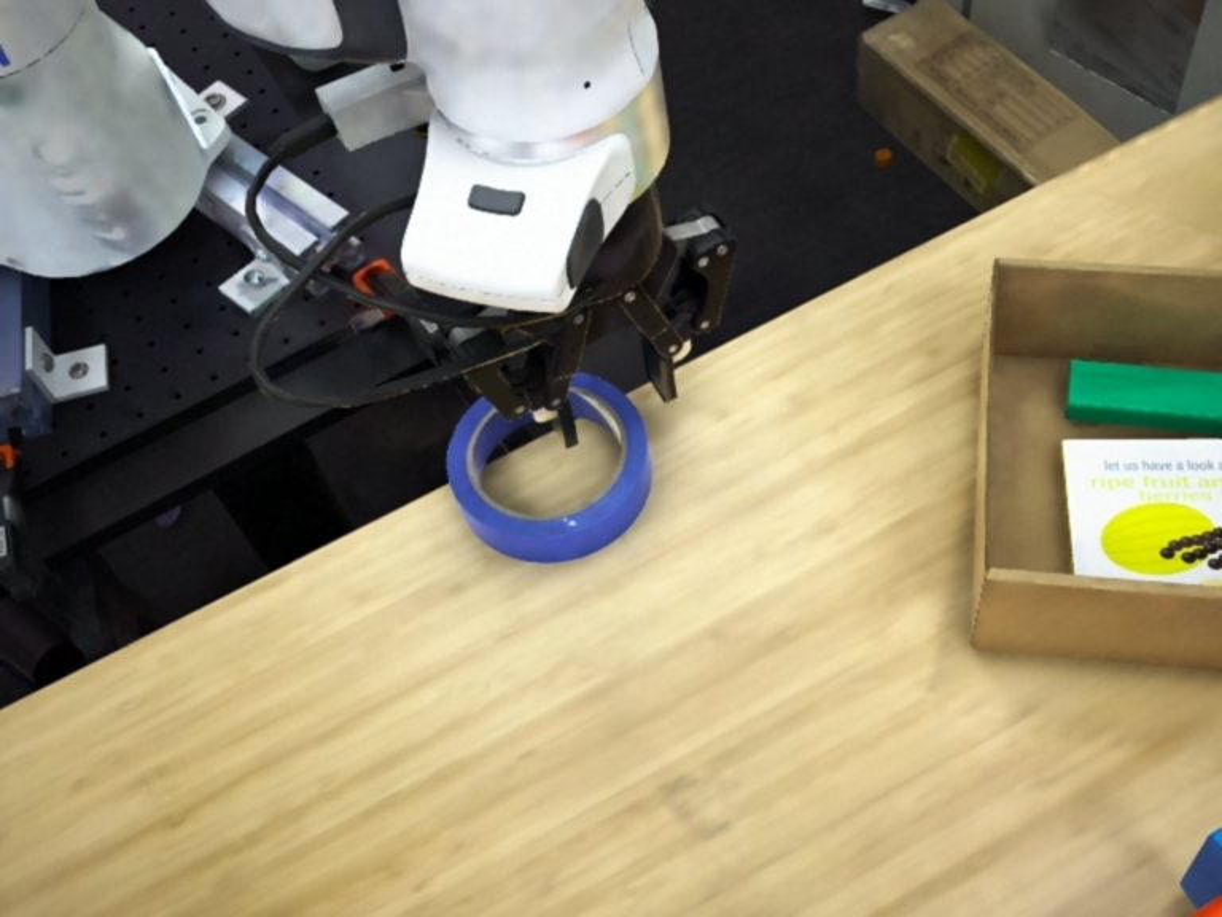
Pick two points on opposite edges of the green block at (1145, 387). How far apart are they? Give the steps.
Actual size ≈ 3.1 cm
Edges: (1142, 426), (1147, 366)
Size in the image = √((1147 - 1142)² + (426 - 366)²) = 60 px
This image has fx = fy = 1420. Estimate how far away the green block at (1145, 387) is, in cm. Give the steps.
Distance = focal length × actual size / size in the image = 1420 × 3.1 / 60 = 73.4 cm
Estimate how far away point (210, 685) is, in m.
0.69
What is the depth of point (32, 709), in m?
0.70
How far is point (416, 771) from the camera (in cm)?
65.4
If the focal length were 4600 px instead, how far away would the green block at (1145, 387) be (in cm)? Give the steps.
Distance = focal length × actual size / size in the image = 4600 × 3.1 / 60 = 237.7 cm
